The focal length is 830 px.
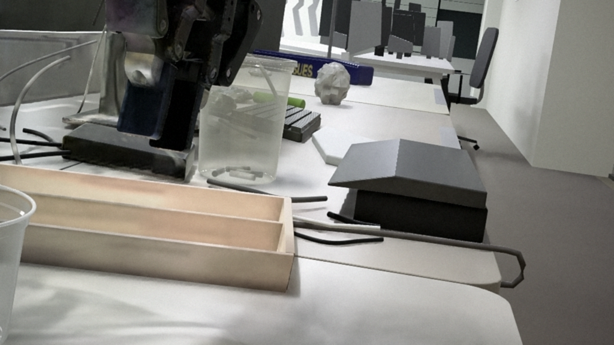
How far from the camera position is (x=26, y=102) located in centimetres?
136.8

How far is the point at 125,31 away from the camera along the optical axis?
1.275 ft

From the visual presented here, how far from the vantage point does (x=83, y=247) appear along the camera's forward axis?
0.555 meters

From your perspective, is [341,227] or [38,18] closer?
[341,227]

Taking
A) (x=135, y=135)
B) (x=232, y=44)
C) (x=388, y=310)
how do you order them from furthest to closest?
(x=388, y=310) → (x=232, y=44) → (x=135, y=135)

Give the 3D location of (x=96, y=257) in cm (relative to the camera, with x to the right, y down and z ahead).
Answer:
(-14.0, 5.7, 55.7)

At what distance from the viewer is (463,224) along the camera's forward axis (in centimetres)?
77.6

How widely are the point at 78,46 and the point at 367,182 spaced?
2.554 ft

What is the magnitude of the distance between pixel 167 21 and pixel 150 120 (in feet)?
0.158

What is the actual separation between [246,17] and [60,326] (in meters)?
0.200

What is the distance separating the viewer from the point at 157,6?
0.380 meters

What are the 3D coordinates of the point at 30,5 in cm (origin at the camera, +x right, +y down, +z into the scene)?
(-47.3, -28.7, 142.4)

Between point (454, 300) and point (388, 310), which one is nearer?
point (388, 310)

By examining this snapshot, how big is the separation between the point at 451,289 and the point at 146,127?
12.14 inches

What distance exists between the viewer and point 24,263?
0.557 meters

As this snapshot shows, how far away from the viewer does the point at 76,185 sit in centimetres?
73.4

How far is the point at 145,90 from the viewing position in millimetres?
406
